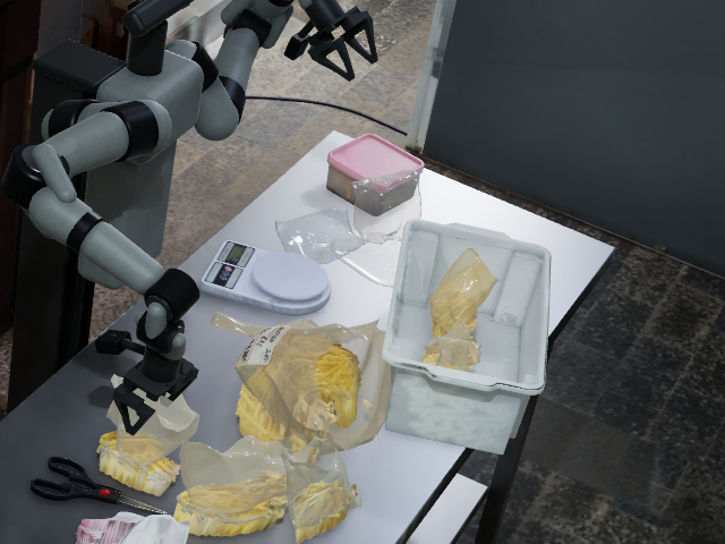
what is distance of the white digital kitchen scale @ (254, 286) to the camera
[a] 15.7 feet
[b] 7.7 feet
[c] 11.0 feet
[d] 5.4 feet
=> [c] 11.0 feet
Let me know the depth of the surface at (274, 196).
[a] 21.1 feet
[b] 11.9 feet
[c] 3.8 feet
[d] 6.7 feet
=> [b] 11.9 feet
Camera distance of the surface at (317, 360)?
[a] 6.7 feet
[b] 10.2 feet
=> [b] 10.2 feet
